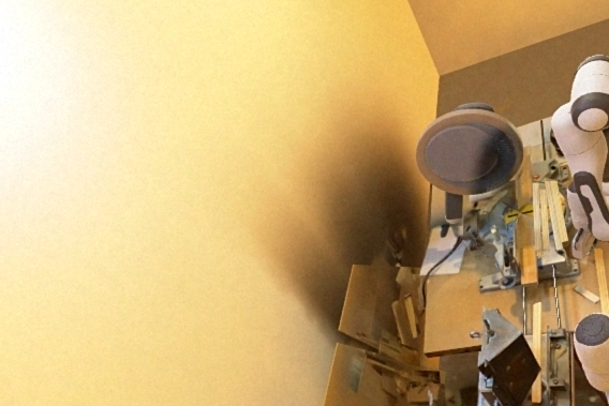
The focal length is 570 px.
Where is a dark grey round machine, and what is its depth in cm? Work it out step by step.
Pixel: (478, 149)
Edges: (460, 106), (557, 293)
Apparent size = sqrt((557 - 460)^2 + (293 - 106)^2) = 211 px
Real size: about 65.2 cm
Depth = focal length * real size / apparent size = 570 * 65.2 / 211 = 176.1 cm
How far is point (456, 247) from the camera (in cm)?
213.6
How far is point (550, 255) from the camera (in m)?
1.850
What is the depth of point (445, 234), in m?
2.254
